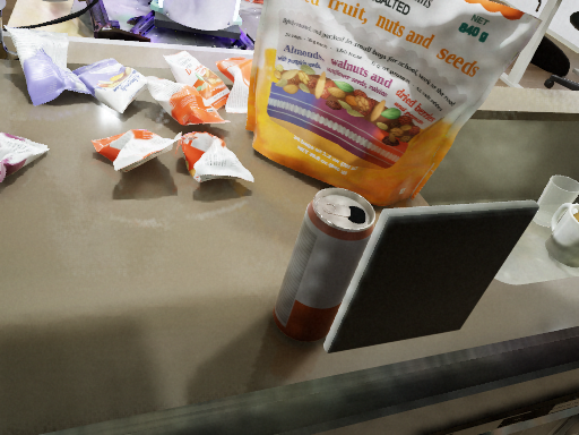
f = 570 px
### Range to the point at (265, 90)?
a: 70.8 cm
b: 103.6 cm
c: 48.4 cm
d: 33.1 cm
a

### Range to the point at (140, 91)?
a: 17.2 cm
b: 73.8 cm
c: 152.8 cm
d: 35.7 cm
b

### Range to the small snack pack seen at (199, 156)?
a: 47.1 cm
b: 66.7 cm
b

### Range to the point at (227, 187)?
a: 67.0 cm
b: 127.3 cm
a

### Range to the point at (407, 128)?
a: 132.5 cm
b: 66.1 cm
b

### Range to the point at (236, 82)?
a: 80.6 cm
b: 159.7 cm
a

